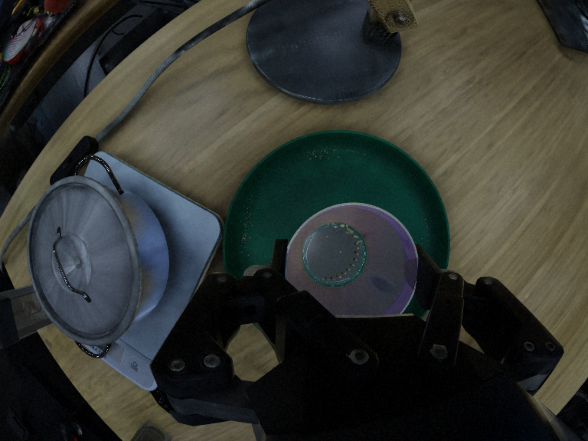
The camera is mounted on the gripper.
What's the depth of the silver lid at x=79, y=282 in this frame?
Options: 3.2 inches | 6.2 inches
6.2 inches

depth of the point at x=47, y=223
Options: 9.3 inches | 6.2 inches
6.2 inches

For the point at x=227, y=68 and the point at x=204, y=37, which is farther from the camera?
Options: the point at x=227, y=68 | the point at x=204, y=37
the point at x=227, y=68

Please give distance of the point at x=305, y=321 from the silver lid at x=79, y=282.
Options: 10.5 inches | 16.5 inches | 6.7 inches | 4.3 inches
6.7 inches

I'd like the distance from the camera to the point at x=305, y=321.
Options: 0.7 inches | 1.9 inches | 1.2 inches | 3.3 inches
3.3 inches

